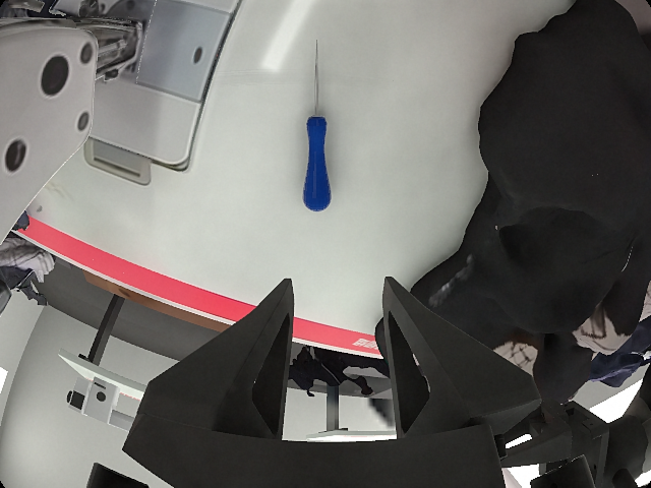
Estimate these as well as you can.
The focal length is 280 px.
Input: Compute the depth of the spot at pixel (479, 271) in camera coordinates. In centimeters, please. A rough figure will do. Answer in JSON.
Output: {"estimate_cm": 20}
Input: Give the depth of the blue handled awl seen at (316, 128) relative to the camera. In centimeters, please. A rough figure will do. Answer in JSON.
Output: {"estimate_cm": 16}
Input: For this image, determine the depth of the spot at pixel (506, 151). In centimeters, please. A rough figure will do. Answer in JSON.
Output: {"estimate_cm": 13}
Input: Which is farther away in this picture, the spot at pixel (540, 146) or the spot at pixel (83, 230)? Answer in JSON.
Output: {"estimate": "spot at pixel (83, 230)"}
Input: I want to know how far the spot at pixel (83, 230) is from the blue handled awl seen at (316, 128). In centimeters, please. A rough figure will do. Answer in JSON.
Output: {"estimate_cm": 30}
